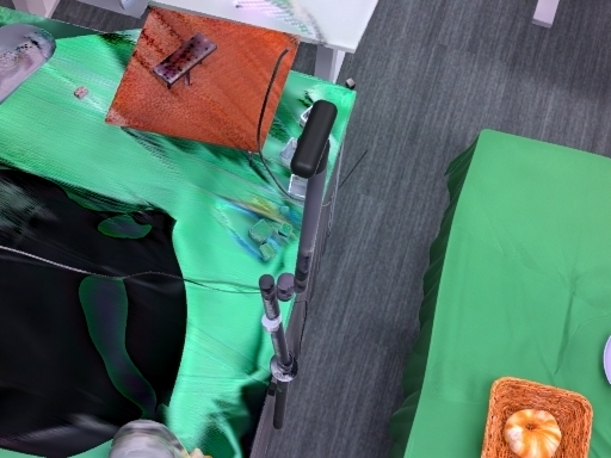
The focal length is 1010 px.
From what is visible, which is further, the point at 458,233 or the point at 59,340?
the point at 458,233

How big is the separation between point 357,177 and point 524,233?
0.88 m

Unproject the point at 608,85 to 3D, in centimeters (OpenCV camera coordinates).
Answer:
(94.3, -44.8, 314.4)

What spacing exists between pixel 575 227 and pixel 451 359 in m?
0.41

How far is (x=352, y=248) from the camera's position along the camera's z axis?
2901 mm

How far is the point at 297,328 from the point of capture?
8.115 ft

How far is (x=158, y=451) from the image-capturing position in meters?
1.78

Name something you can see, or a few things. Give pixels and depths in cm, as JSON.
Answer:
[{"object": "yellow orange bread", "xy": [544, 444], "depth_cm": 194.6}]

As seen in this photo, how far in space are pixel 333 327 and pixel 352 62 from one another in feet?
2.81

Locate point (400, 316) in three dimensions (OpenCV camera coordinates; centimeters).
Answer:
(26.6, 24.6, 283.1)

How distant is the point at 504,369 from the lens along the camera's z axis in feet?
6.78

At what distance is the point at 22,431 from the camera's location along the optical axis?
1.85 m

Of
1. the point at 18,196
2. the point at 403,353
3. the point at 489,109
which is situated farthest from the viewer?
the point at 489,109

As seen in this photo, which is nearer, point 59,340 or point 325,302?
point 59,340

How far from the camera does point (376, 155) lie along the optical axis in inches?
118.75

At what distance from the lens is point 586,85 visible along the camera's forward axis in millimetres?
3140

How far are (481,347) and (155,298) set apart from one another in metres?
0.67

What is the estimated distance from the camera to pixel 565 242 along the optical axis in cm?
217.7
